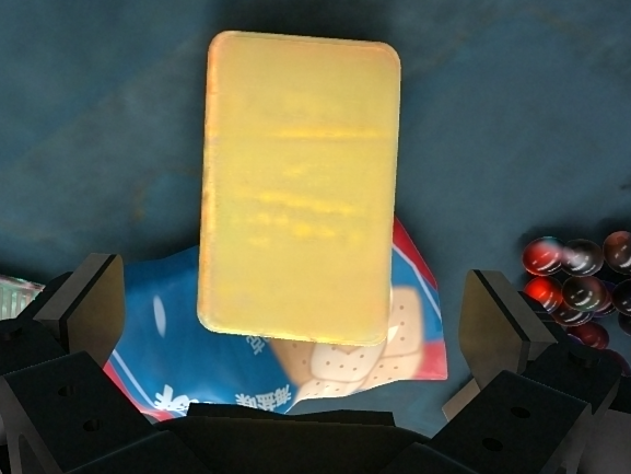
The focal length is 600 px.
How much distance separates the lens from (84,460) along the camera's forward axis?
0.224 feet

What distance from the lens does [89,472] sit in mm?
63

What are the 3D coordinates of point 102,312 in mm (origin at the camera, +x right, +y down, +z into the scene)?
(-48, 17, 132)

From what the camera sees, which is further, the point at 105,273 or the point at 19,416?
the point at 105,273

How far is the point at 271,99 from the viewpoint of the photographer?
20.7cm

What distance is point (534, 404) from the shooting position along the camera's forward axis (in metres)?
0.09

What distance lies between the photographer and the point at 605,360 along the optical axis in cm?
10.7

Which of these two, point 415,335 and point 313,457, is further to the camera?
point 415,335

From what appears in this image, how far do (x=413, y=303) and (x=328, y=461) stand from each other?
0.674 feet

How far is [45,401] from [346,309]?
0.15 meters

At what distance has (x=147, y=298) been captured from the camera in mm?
270

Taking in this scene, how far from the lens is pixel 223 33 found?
0.666ft

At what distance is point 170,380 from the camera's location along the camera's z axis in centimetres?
26.2

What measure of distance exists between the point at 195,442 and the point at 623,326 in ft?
0.94

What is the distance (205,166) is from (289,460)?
0.15 meters

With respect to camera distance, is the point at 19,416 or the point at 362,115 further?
the point at 362,115

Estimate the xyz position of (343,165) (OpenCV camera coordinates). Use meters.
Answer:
(0.010, -0.025, 0.213)
